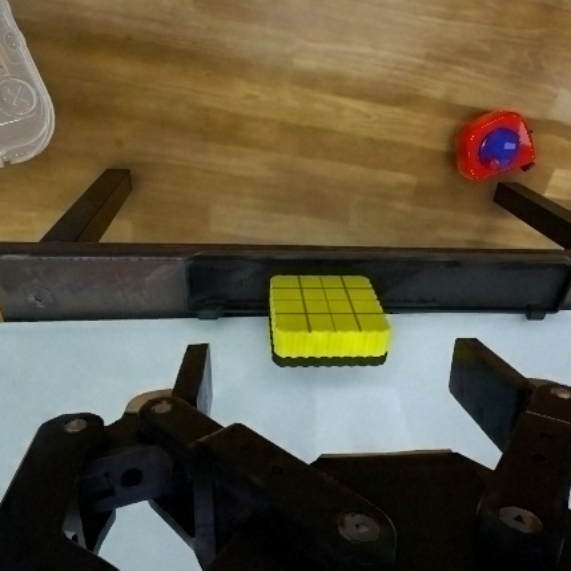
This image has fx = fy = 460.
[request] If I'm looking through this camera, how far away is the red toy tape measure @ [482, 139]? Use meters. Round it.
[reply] 0.38
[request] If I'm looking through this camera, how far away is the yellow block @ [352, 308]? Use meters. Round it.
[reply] 0.21
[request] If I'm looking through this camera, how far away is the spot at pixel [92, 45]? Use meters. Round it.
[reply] 0.35
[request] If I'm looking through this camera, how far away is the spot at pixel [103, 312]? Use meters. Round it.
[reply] 0.24
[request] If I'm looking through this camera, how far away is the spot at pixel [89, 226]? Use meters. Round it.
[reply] 0.29
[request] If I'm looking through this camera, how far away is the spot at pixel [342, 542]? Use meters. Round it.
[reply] 0.07
